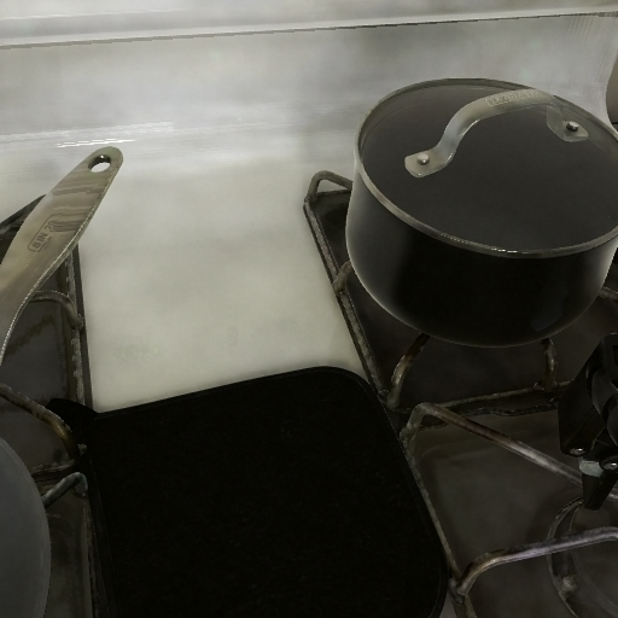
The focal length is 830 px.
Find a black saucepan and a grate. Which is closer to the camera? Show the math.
Black saucepan: at (495, 309), depth ≈ 46.3 cm
Grate: at (496, 557), depth ≈ 40.7 cm
Comparison: 40.7 < 46.3
Closer: grate
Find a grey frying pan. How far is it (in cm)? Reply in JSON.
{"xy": [82, 200], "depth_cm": 44.6}
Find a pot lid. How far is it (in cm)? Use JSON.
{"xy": [429, 163], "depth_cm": 46.5}
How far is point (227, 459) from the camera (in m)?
0.47
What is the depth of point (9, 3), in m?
0.52
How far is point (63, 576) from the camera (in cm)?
44.4
